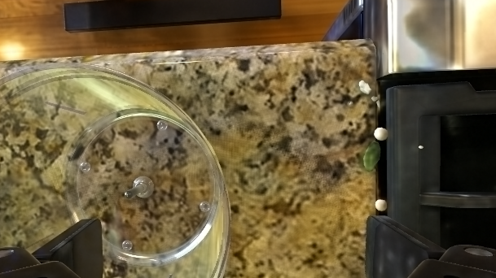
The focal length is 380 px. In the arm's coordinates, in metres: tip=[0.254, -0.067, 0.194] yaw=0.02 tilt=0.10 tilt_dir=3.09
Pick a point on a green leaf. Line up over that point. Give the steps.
Green leaf: at (368, 158)
Where the gripper would land: (246, 183)
Gap right in the image ≈ 0.078 m
Gap up in the image ≈ 0.017 m
Image right, in the arm's axes = (cos(yaw), sin(yaw)) = (cos(0.02), sin(0.02)) = (1.000, 0.020)
Image up, in the arm's axes = (-sin(yaw), cos(yaw)) = (-0.020, 1.000)
Move = gap right · image right + gap up · image up = 0.078 · (1.000, 0.020) + 0.017 · (-0.020, 1.000) = (0.078, 0.019) m
Goal = tip + move = (0.254, -0.067) + (0.078, 0.019) = (0.332, -0.048) m
Distance to move = √(0.078² + 0.019²) = 0.080 m
Already lined up (within 0.02 m)? 0.080 ≥ 0.02, so no
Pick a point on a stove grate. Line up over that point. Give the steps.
Stove grate: at (422, 199)
Where the gripper would land: (246, 183)
Gap right in the image ≈ 0.105 m
Gap up in the image ≈ -0.005 m
Image right, in the arm's axes = (cos(yaw), sin(yaw)) = (cos(0.02), sin(0.02)) = (1.000, 0.020)
Image up, in the arm's axes = (-sin(yaw), cos(yaw)) = (-0.020, 1.000)
Move = gap right · image right + gap up · image up = 0.105 · (1.000, 0.020) + (-0.005) · (-0.020, 1.000) = (0.105, -0.003) m
Goal = tip + move = (0.254, -0.067) + (0.105, -0.003) = (0.359, -0.070) m
Distance to move = √(0.105² + (-0.003)²) = 0.105 m
Already lined up (within 0.02 m)? 0.105 ≥ 0.02, so no
